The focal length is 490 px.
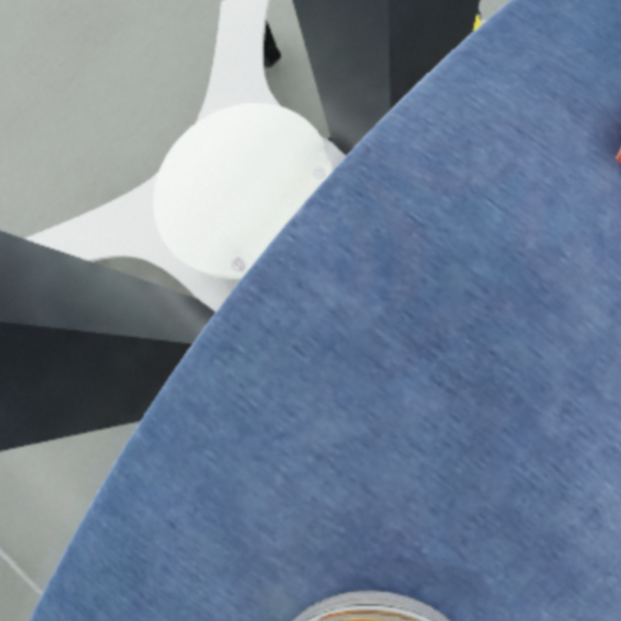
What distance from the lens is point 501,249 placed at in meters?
0.172

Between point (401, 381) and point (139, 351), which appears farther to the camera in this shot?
point (139, 351)

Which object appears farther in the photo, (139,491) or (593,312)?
(139,491)

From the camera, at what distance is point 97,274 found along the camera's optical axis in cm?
52.6

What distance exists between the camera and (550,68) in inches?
7.02

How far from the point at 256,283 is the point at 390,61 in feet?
1.145

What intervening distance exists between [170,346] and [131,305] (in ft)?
0.216

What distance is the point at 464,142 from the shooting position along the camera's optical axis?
0.180 m

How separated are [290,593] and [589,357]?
151mm

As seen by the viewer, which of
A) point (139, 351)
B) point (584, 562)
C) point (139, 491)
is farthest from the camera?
point (139, 351)

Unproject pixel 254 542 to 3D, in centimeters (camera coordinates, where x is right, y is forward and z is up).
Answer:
(-2.4, 17.5, -9.0)

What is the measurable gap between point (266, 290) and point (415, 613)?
0.134m

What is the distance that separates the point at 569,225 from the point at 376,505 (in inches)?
5.19

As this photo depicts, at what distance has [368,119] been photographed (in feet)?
1.971

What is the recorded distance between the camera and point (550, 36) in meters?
0.180

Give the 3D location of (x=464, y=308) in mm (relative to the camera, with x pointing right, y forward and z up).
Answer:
(56, 172, 1)

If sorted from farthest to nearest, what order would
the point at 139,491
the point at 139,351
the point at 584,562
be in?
the point at 139,351 > the point at 139,491 > the point at 584,562

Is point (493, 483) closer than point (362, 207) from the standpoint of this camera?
Yes

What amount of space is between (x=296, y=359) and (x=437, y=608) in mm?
113

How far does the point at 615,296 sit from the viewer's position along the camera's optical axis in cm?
16.2

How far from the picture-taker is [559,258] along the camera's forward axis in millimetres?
168

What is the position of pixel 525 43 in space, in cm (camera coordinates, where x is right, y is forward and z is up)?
(8.9, 18.2, 12.4)

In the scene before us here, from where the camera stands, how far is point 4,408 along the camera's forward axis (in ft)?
1.115
